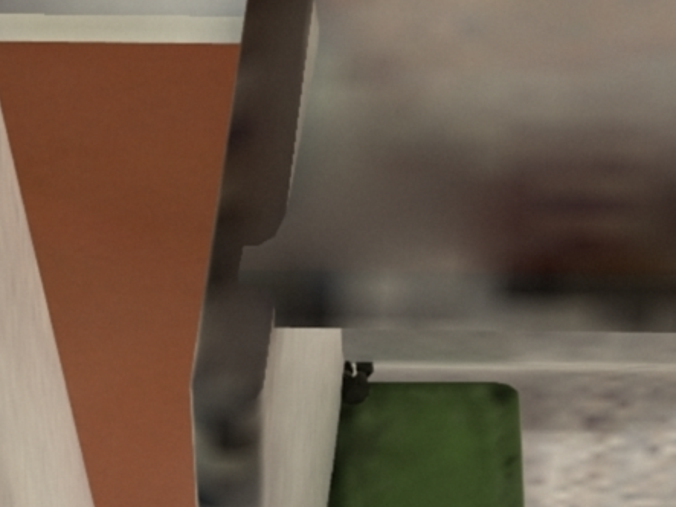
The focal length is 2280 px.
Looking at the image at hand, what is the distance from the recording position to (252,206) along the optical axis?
0.051 meters

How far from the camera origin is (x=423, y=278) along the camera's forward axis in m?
0.050

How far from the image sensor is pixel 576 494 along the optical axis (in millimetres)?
116

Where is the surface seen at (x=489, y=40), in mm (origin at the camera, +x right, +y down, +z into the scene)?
(4, -5, 58)

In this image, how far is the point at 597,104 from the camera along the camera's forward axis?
55 mm

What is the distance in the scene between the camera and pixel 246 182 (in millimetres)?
51

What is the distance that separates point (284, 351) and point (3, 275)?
0.061 feet

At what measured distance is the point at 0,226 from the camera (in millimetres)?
71

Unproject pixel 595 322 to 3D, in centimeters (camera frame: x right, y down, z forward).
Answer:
(0.6, 0.2, 5.1)

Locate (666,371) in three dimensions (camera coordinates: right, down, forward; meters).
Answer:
(0.015, 0.005, 0.103)

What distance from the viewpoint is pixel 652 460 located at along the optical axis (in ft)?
0.369

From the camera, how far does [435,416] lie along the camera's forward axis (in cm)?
8.5

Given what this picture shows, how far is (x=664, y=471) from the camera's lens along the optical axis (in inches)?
4.47
